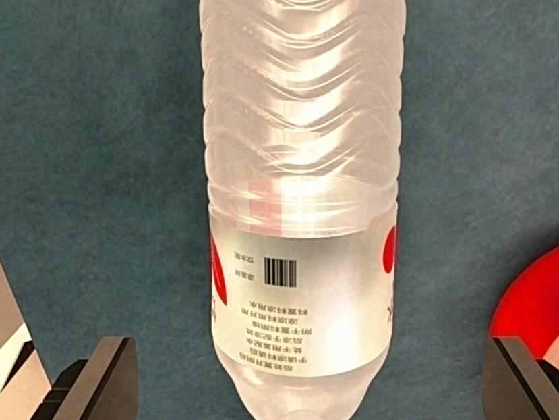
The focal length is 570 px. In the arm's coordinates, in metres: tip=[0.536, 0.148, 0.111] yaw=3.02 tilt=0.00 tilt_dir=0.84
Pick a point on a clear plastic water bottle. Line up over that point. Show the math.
Clear plastic water bottle: at (268, 105)
Where the gripper would land: (307, 293)
Offset right in the picture ≈ -0.012 m
Offset up in the picture ≈ 0.059 m
Picture right, in the arm's axes = (cos(yaw), sin(yaw)) = (cos(3.02), sin(3.02)) = (-0.993, 0.121)
Picture up, in the arm's axes = (-sin(yaw), cos(yaw)) = (-0.121, -0.993)
Move = offset right × picture right + offset up × picture up = -0.012 × (-0.993, 0.121) + 0.059 × (-0.121, -0.993) = (0.005, -0.060) m
New position = tip + move = (0.536, 0.148) + (0.005, -0.060) = (0.541, 0.088) m
Length of the move = √(0.005² + (-0.060)²) = 0.060 m
Lined up before moving (within 0.02 m)? 0.060 ≥ 0.02, so no
